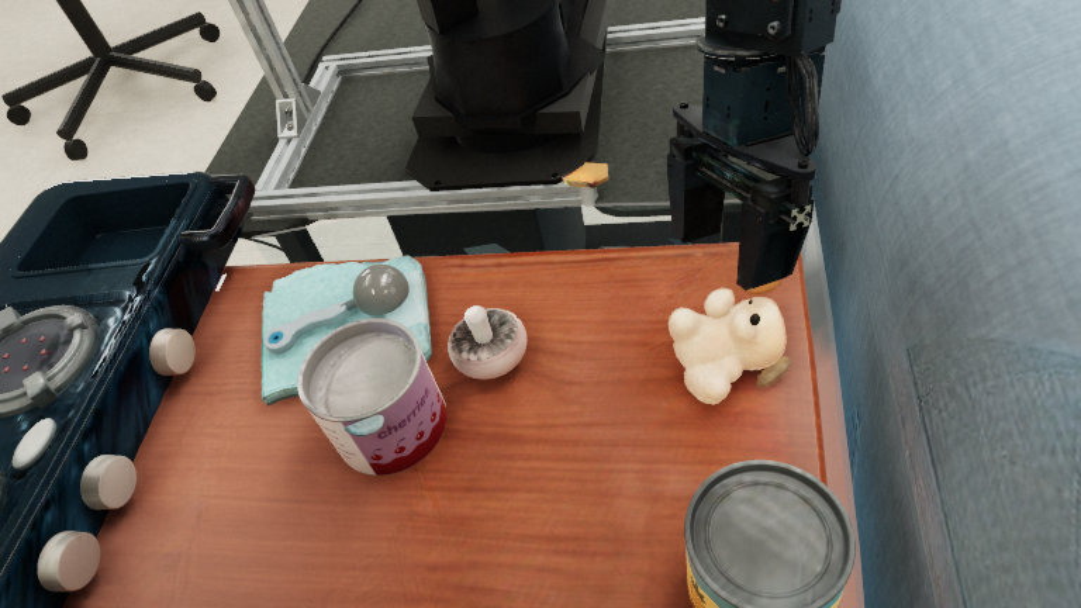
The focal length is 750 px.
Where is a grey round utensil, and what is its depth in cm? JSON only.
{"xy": [389, 292], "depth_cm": 46.2}
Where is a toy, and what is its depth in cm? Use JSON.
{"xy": [722, 339], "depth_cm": 39.2}
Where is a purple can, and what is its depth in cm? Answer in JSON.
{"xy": [406, 434], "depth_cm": 38.6}
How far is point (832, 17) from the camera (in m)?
0.298
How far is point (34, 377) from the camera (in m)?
0.424
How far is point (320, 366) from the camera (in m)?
0.400
